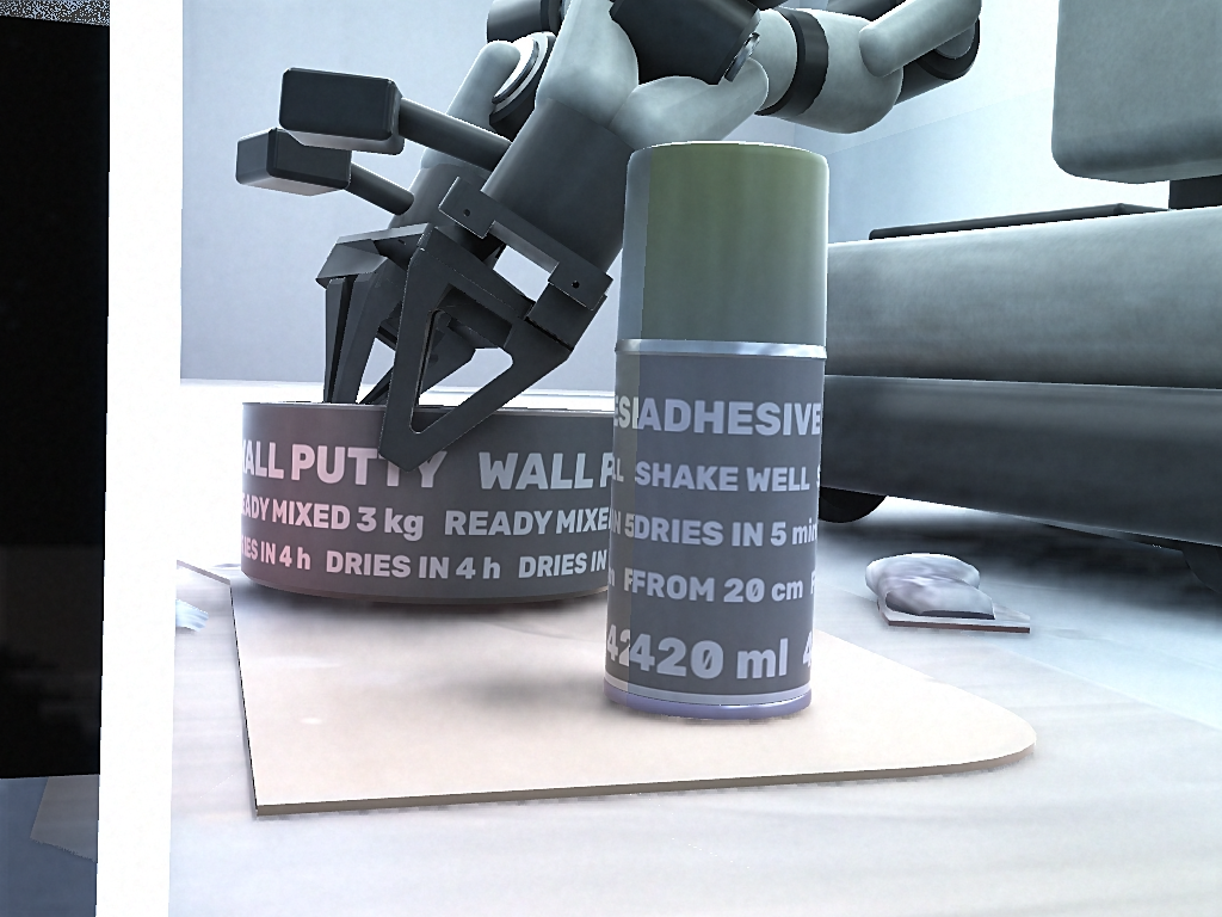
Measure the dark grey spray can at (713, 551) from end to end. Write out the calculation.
True size ≈ 10.8 cm
Edges: (707, 719), (721, 341)
Size in the image = √((721 - 707)² + (719 - 341)²) = 378 px
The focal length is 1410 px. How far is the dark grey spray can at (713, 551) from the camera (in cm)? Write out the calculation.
Depth = focal length · true size / size in the image = 1410 · 10.8 / 378 = 40.3 cm
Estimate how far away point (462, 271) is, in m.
0.511
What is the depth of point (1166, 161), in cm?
84.7
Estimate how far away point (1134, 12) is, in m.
0.850
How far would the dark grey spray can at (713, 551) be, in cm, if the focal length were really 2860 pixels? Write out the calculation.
Depth = focal length · true size / size in the image = 2860 · 10.8 / 378 = 81.7 cm
